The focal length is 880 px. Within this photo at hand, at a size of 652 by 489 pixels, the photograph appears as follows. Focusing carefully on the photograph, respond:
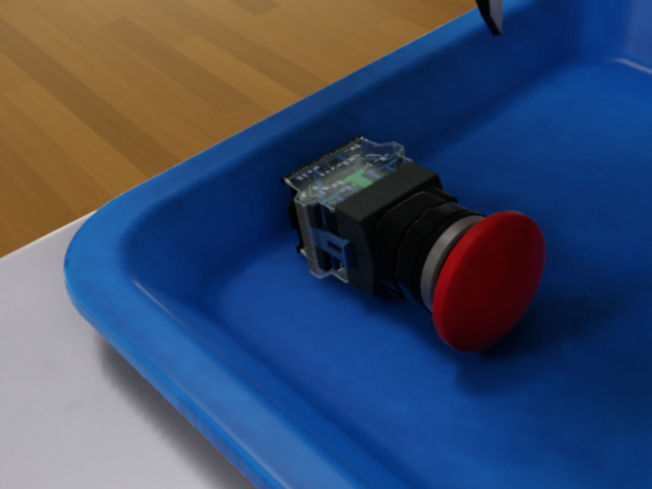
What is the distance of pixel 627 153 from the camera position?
0.294 m

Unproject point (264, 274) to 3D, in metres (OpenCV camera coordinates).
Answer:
(-0.019, 0.009, 0.268)

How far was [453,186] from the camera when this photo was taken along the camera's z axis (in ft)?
0.955

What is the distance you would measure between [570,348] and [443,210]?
1.96 inches

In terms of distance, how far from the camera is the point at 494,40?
0.326 m

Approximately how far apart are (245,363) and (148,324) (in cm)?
2.6

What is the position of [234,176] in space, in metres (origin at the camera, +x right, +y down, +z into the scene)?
(-0.028, -0.021, 0.274)

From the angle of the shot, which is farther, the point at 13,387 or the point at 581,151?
the point at 581,151

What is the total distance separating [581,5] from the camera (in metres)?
0.344

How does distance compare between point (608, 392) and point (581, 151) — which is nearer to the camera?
point (608, 392)

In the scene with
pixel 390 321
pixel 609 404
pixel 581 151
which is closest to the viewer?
pixel 609 404

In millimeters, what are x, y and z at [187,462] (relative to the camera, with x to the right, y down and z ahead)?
(-35, 54, 219)

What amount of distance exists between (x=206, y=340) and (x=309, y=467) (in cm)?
5.1

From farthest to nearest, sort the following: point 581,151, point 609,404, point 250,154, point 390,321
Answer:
1. point 581,151
2. point 250,154
3. point 390,321
4. point 609,404

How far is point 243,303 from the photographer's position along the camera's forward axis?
0.259 metres

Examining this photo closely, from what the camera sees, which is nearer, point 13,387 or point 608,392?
point 608,392

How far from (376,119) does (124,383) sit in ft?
0.399

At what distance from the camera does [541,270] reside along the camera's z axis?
0.231 m

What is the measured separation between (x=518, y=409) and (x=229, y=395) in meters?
0.072

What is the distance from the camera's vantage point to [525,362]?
0.228 meters

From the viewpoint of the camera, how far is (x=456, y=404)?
0.220 meters

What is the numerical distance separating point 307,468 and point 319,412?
0.130ft

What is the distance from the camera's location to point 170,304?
23.7 cm
